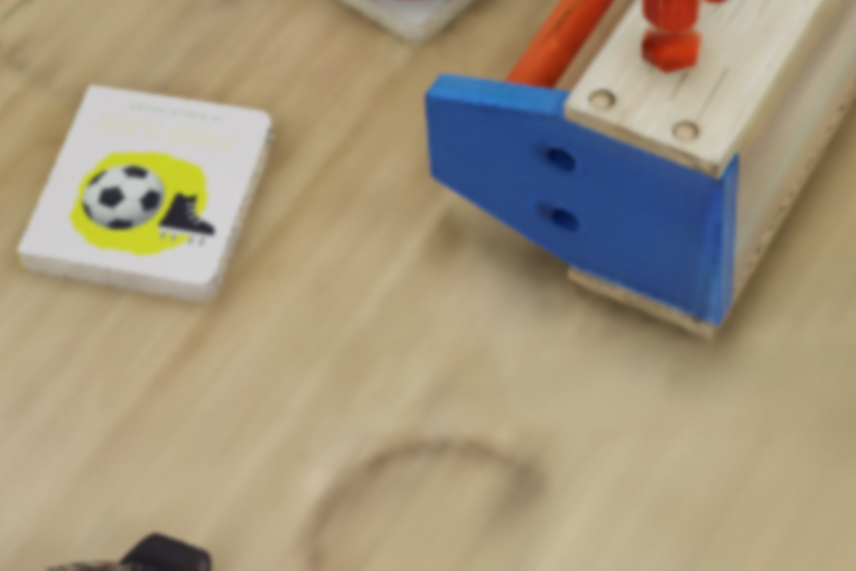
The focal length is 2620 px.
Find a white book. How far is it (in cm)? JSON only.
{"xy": [108, 207], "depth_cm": 116.8}
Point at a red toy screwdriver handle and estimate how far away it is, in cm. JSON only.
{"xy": [666, 11], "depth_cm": 104.2}
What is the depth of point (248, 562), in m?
1.056
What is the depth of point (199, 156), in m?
1.186
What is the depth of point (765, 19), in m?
1.088
